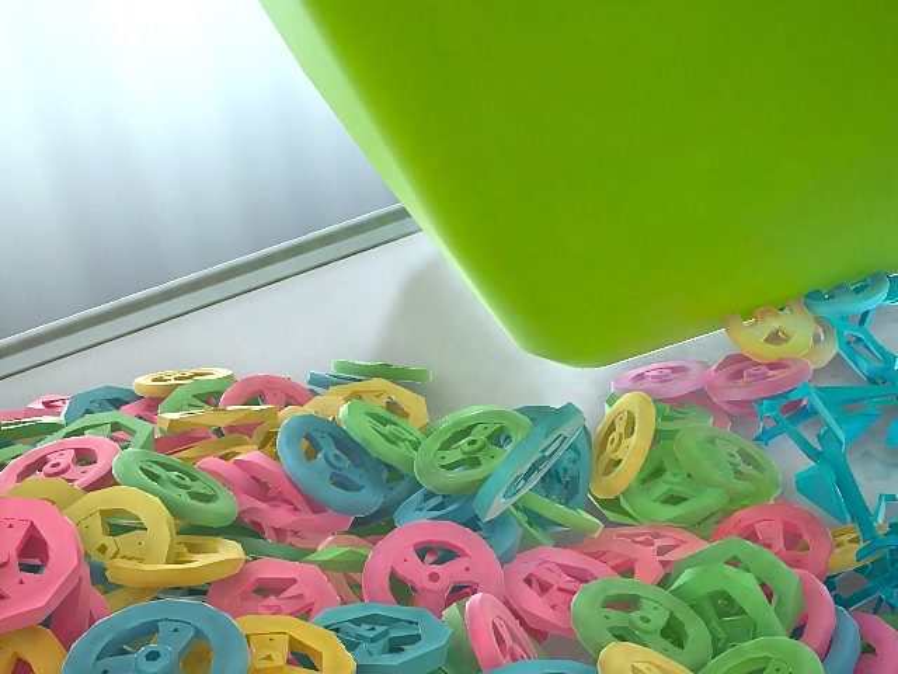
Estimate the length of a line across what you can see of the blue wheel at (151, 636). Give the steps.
Physical size: about 2.7 cm
Edges: (83, 636), (243, 636)
Apparent size = 243 - 83 = 160 px
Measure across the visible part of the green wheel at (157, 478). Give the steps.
Physical size: about 3.0 cm
Edges: (115, 457), (235, 518)
Apparent size = sqrt((235 - 115)^2 + (518 - 457)^2) = 135 px
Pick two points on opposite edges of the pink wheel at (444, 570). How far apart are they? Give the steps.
Physical size: about 3.0 cm
Edges: (370, 551), (504, 587)
Apparent size = sqrt((504 - 370)^2 + (587 - 551)^2) = 139 px
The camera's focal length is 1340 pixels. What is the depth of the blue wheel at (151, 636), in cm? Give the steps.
Distance from the camera = focal length * physical size / apparent size = 1340 * 2.7 / 160 = 22.6 cm
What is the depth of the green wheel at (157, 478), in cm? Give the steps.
Distance from the camera = focal length * physical size / apparent size = 1340 * 3.0 / 135 = 29.8 cm
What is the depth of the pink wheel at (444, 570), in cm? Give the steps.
Distance from the camera = focal length * physical size / apparent size = 1340 * 3.0 / 139 = 28.9 cm
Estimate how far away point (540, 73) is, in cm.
30.0
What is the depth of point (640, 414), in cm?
35.1
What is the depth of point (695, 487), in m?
0.349
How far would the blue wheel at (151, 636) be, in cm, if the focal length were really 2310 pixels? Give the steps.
Distance from the camera = focal length * physical size / apparent size = 2310 * 2.7 / 160 = 39.0 cm
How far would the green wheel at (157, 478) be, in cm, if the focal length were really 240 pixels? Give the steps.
Distance from the camera = focal length * physical size / apparent size = 240 * 3.0 / 135 = 5.3 cm
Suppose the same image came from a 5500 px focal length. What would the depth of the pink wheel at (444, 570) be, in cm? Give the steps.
Distance from the camera = focal length * physical size / apparent size = 5500 * 3.0 / 139 = 118.7 cm
